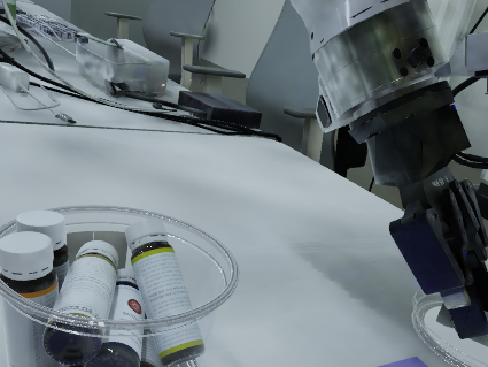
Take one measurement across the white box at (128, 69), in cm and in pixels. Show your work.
Actual size ≈ 15.4 cm
Endpoints: (79, 62), (167, 75)
Size in pixels = √((167 - 79)² + (75 - 62)²) = 89 px
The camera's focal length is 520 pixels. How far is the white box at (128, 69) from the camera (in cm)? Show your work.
Distance from the camera = focal length · actual size / size in pixels = 520 · 15.4 / 89 = 90.0 cm
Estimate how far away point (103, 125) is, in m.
0.70
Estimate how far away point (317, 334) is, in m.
0.36
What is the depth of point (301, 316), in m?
0.38
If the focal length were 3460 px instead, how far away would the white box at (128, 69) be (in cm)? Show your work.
Distance from the camera = focal length · actual size / size in pixels = 3460 · 15.4 / 89 = 598.7 cm
